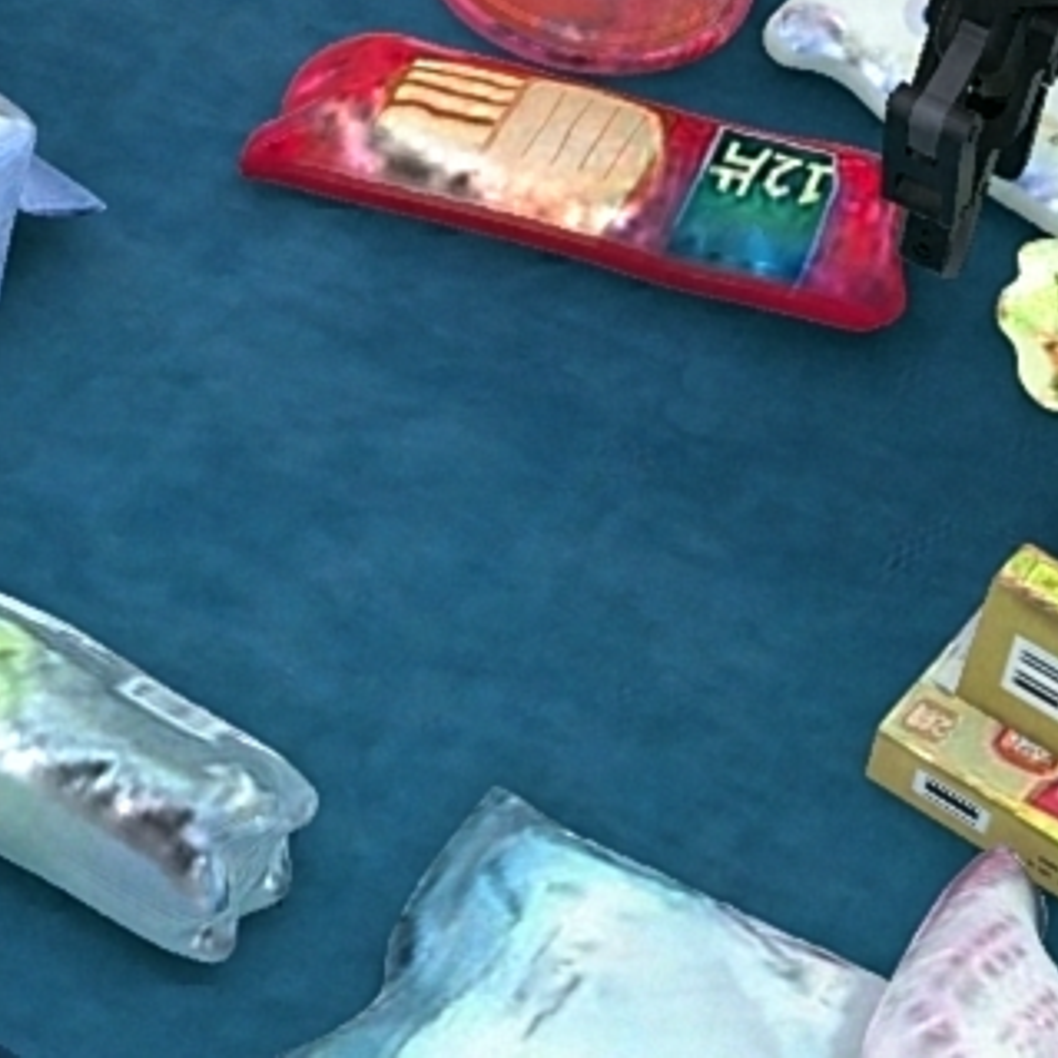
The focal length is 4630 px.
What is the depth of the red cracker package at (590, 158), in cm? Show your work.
Physical size ≈ 5.8 cm
Edges: (566, 254), (608, 89)
Size in pixels = √((608 − 566)² + (254 − 89)²) = 170 px
Depth = focal length × physical size / size in pixels = 4630 × 5.8 / 170 = 158.0 cm
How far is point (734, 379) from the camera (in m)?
1.548
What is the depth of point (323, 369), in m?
1.523
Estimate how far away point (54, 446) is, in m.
1.482
